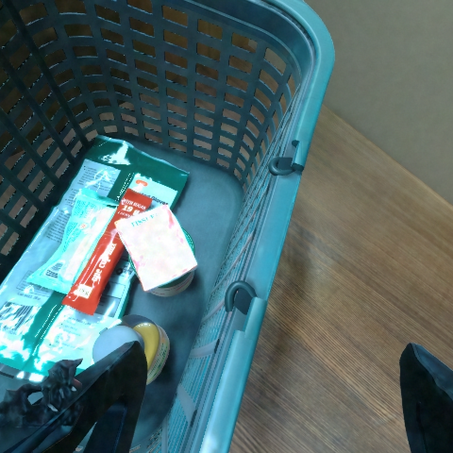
find the forward offset of the red coffee stick packet seen at (107, 248) from the fingertips along the tool axis
Tell me briefly.
=> Something like 9.6 inches.
Ignoring left-right and up-down, how far ahead of the fingers along the tool axis is the pink tissue pack seen at (147, 243)? Tell me briefly.
=> 7.9 inches from the fingertips.
The distance from the gripper fingertips to the jar seen at (182, 284) is what? Answer in a sentence.
=> Distance is 11.4 inches.
Is the gripper to the left of the red coffee stick packet seen at (107, 248) in the image?
=> No.
